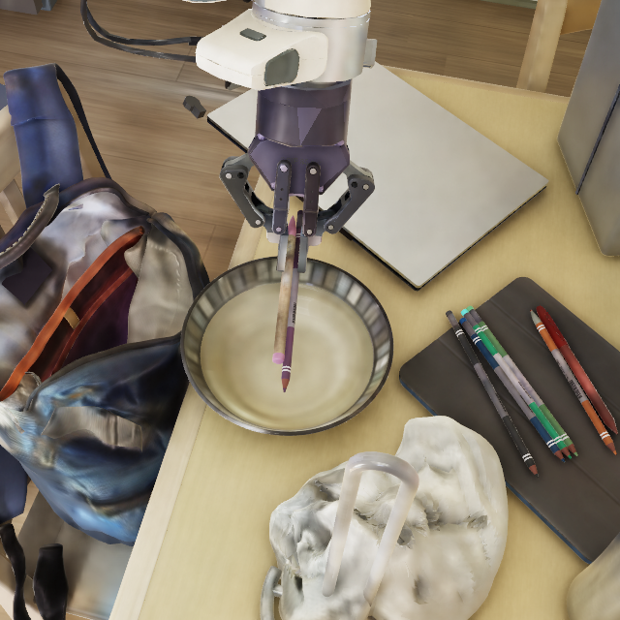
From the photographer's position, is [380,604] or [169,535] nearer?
[380,604]

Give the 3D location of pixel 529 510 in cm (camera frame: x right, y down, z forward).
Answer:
(19.9, 18.1, 75.1)

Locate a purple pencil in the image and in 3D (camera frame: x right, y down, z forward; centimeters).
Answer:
(295, 275), at (-1.3, -3.1, 73.9)

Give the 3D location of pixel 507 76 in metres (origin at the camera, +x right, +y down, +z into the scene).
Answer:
(0.542, -0.644, 2.283)

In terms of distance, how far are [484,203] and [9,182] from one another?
1.715ft

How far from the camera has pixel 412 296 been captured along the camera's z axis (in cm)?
88.2

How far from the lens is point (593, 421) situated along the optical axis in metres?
0.787

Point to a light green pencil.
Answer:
[475, 315]

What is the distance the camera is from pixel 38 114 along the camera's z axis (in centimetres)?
87.2

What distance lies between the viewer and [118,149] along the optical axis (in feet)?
6.746

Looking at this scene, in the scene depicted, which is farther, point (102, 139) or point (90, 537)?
point (102, 139)

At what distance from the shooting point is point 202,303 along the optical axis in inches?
31.50

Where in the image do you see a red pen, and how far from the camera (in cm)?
[610,424], 78.1 cm

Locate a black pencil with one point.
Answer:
[494,396]

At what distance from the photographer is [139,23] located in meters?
2.343

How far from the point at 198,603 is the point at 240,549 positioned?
56 millimetres

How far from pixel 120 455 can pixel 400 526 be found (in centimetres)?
37.6

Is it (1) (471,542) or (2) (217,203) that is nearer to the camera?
(1) (471,542)

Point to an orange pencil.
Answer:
(570,378)

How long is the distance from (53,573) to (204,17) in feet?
5.977

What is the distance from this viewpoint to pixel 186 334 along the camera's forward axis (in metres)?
0.774

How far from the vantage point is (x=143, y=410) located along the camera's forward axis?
0.784 m
